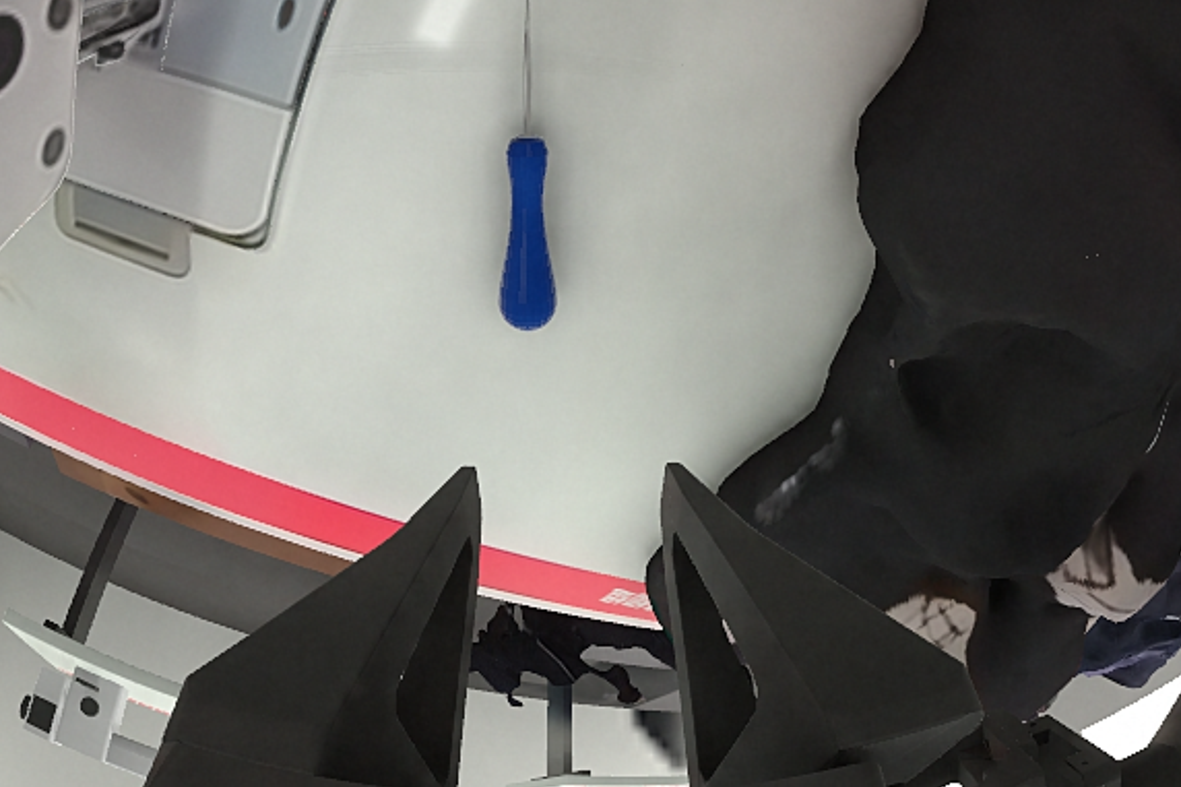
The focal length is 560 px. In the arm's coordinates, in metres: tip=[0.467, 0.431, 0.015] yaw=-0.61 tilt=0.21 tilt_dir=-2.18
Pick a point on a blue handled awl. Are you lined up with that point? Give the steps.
Blue handled awl: at (527, 162)
Going straight down, the gripper lands at: (564, 232)
Gap right in the picture ≈ -0.011 m
Gap up in the picture ≈ 0.033 m
Picture right, in the arm's axes = (cos(yaw), sin(yaw)) = (cos(-0.61), sin(-0.61)) = (0.820, -0.573)
Picture up, in the arm's axes = (-sin(yaw), cos(yaw)) = (0.573, 0.820)
Move = gap right × picture right + gap up × picture up = -0.011 × (0.820, -0.573) + 0.033 × (0.573, 0.820) = (0.010, 0.033) m
New position = tip + move = (0.467, 0.431) + (0.010, 0.033) = (0.477, 0.464) m
Length of the move = √(0.010² + 0.033²) = 0.034 m
Lined up (within 0.02 m)? 0.034 ≥ 0.02, so no
